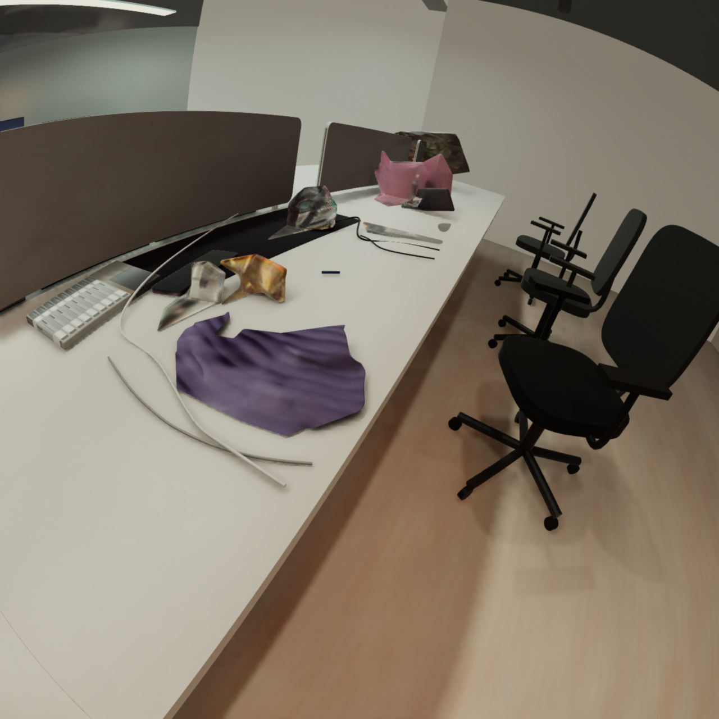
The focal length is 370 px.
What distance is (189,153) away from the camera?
0.76m

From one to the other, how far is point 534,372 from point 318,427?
93.9cm

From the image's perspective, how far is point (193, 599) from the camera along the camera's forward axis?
0.24 m

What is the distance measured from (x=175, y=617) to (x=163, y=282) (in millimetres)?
590

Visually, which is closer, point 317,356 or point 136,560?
point 136,560

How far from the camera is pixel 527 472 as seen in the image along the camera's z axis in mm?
1401

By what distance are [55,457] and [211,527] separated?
0.20m

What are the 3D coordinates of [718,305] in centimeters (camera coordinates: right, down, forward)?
(103.8, -15.7, 70.8)

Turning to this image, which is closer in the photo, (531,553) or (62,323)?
(62,323)

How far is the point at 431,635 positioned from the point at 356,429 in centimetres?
82.0

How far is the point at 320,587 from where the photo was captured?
0.92 m

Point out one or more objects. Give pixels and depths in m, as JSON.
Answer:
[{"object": "purple cloth", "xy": [268, 364], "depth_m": 0.478}, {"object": "long grey tapered strip", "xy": [369, 227], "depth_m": 1.189}, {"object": "white cable", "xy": [215, 439], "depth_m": 0.372}, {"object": "golden bag", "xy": [258, 278], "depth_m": 0.643}]

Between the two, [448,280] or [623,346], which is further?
[623,346]

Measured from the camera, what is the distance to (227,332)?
555 mm

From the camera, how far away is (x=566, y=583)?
3.213ft

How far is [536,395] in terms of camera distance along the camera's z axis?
102.3 centimetres

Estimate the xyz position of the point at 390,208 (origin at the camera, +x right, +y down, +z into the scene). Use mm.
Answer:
(135, -666, 1539)

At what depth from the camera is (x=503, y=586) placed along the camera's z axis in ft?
3.19
